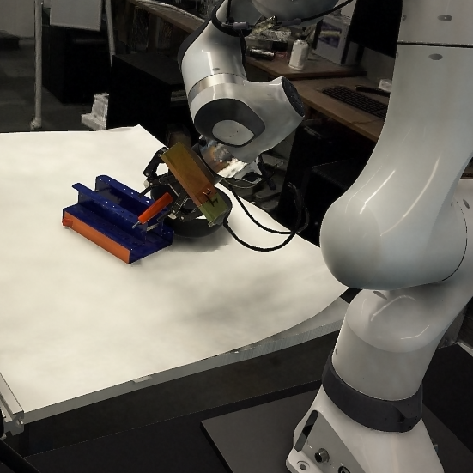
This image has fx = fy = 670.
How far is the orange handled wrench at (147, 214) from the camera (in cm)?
123.3
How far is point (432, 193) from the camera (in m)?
0.644
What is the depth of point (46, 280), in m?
1.172
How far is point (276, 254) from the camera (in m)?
1.336
